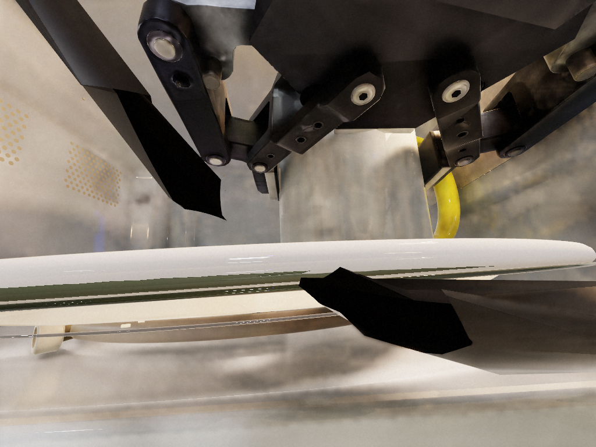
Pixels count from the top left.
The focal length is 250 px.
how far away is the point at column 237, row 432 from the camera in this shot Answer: 24 mm, roughly.
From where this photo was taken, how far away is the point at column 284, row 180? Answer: 129 mm.
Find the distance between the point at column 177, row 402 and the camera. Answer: 28 mm.
